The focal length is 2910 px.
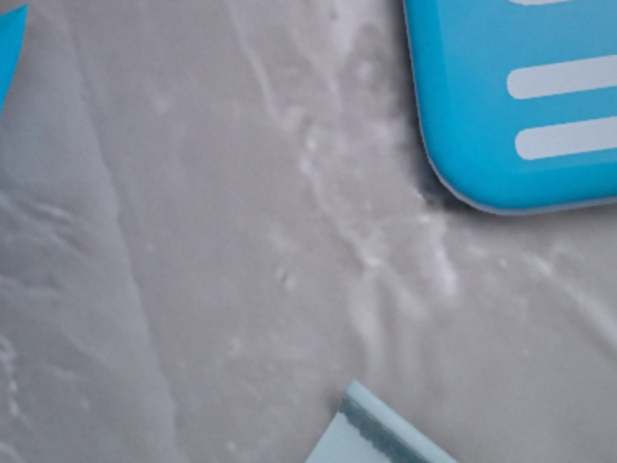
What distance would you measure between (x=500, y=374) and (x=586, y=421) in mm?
16

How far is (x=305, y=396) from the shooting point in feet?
1.582

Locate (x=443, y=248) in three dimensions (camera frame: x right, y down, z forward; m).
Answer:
(0.022, 0.003, 0.483)

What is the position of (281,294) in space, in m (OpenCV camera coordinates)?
(-0.004, 0.010, 0.485)

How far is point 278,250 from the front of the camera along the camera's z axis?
48.6 centimetres

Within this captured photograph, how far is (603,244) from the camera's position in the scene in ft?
1.578

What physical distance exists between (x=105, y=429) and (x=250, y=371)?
2.6 cm

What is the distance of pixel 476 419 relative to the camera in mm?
479

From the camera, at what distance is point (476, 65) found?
1.551ft

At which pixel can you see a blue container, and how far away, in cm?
(573, 71), 47.1 cm

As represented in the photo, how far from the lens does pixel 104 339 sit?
48.7 cm

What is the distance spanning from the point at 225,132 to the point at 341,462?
2.32 inches

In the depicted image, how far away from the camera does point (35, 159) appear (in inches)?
19.36

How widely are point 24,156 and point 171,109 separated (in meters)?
0.026

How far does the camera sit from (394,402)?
1.577 feet
